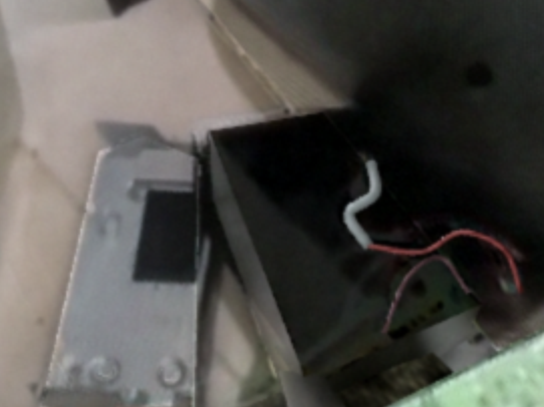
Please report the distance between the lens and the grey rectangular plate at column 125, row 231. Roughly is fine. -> approx. 62 cm
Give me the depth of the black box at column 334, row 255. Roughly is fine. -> approx. 55 cm
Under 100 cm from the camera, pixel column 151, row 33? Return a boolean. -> true
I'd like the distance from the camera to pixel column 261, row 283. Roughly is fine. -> approx. 55 cm
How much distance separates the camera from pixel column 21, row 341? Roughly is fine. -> approx. 59 cm
